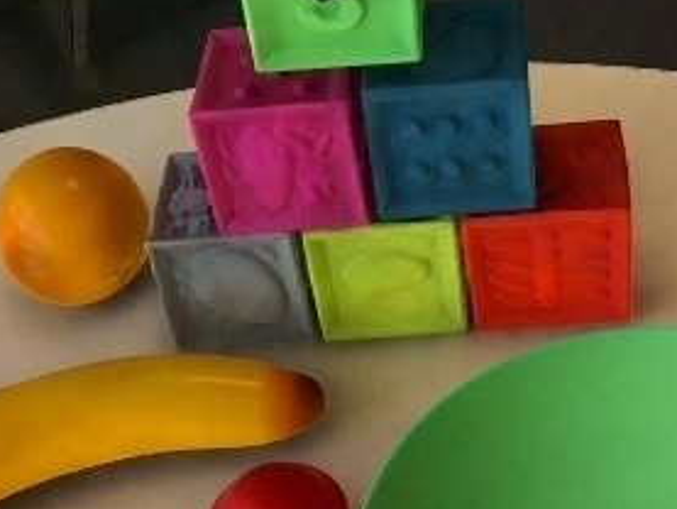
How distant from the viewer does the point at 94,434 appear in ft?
1.592

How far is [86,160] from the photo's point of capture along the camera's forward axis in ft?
1.823

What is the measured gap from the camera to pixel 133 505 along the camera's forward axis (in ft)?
1.619

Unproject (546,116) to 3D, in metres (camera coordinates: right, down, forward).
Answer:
(0.092, -0.061, 0.630)

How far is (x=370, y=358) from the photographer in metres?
0.531

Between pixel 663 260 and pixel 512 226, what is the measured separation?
80mm

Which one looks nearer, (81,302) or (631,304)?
(631,304)

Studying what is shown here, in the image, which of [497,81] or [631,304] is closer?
[497,81]

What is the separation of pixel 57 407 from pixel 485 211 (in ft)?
0.526

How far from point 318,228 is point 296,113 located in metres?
0.048

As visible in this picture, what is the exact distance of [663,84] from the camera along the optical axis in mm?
636

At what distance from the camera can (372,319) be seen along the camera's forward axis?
53.5cm

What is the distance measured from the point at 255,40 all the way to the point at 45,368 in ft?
0.555

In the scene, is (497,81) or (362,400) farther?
(362,400)

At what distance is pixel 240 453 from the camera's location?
50.4 cm

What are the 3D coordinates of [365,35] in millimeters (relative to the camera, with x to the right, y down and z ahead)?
(9, -70, 460)

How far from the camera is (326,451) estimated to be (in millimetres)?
499
